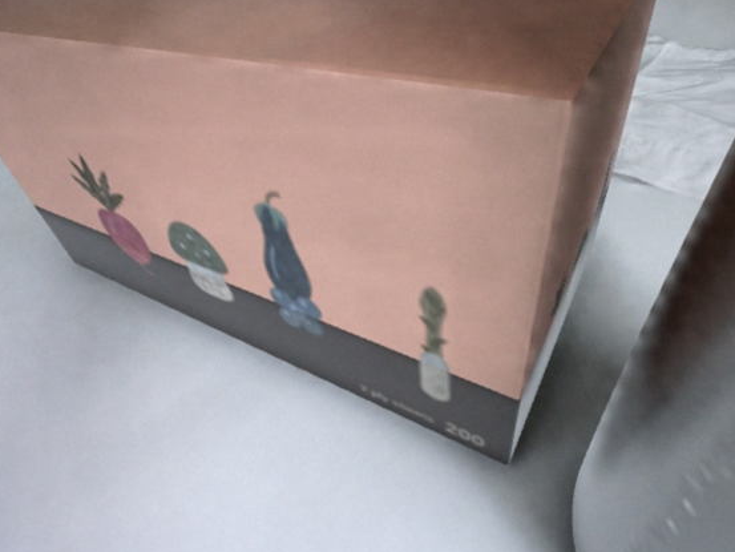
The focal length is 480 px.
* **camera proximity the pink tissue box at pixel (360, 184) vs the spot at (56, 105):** The pink tissue box at pixel (360, 184)
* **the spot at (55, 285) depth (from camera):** 24.6 centimetres
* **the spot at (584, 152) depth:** 10.0 centimetres
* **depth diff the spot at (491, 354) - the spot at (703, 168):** -13.0 centimetres
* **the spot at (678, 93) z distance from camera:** 32.0 centimetres
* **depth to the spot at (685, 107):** 29.5 centimetres
